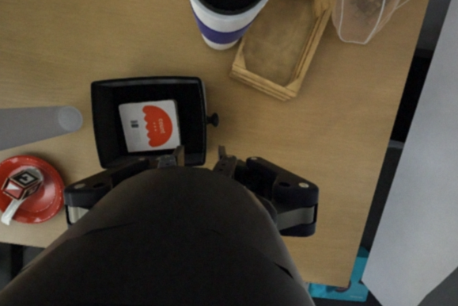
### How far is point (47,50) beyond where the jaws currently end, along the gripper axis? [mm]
Close to 158 mm.

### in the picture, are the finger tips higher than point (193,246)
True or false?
True.

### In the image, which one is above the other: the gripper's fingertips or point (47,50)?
Point (47,50) appears above the gripper's fingertips in the image.

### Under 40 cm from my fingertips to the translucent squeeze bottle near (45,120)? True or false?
True.

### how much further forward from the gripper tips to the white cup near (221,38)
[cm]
6.6 cm from the fingertips.

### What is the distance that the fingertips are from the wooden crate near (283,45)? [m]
The wooden crate near (283,45) is 0.254 m away.

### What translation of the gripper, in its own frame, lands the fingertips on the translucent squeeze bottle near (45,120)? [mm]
The gripper should go 225 mm to the left, 28 mm up and 74 mm forward.

